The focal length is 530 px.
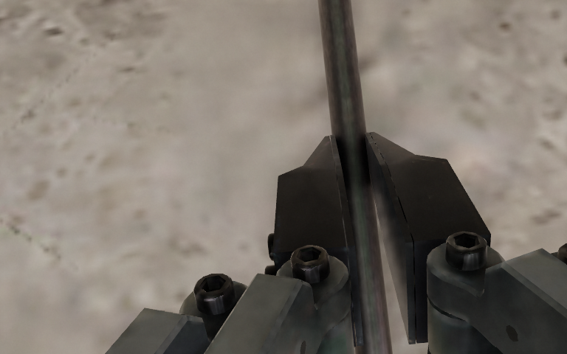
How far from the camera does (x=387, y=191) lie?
0.312 ft

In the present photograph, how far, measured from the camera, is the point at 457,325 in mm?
71

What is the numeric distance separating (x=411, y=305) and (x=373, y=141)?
47mm

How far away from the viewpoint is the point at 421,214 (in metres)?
0.084

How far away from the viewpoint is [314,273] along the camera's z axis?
6.9 cm

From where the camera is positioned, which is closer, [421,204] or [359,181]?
[421,204]

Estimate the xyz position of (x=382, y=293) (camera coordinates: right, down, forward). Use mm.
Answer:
(23, 27, 124)

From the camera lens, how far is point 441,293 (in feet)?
0.228

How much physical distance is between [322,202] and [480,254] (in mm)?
31

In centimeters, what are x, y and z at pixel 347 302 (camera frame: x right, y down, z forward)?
(0.9, 1.7, 7.2)

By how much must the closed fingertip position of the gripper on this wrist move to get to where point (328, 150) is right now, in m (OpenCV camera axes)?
(-0.007, 0.003, -0.020)

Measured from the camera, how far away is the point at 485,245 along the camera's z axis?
6.8 centimetres

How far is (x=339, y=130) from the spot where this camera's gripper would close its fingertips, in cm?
0.8

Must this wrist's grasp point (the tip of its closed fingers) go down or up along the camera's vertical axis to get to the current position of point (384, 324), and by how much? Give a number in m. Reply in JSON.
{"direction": "down", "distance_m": 0.043}

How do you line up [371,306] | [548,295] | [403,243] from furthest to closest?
[371,306] > [403,243] > [548,295]

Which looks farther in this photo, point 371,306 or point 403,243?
point 371,306

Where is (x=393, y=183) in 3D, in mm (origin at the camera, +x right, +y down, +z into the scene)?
(20, 1, 96)

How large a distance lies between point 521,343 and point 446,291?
12 mm

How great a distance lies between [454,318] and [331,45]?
83 millimetres

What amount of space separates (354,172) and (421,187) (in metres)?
0.037

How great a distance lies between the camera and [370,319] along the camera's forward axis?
0.401 ft

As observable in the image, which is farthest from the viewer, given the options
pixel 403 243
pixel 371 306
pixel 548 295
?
pixel 371 306

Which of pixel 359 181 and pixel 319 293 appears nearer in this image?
pixel 319 293

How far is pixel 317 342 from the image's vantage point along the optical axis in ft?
0.219

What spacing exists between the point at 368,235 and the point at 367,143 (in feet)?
0.072

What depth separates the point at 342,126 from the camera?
5.14 inches
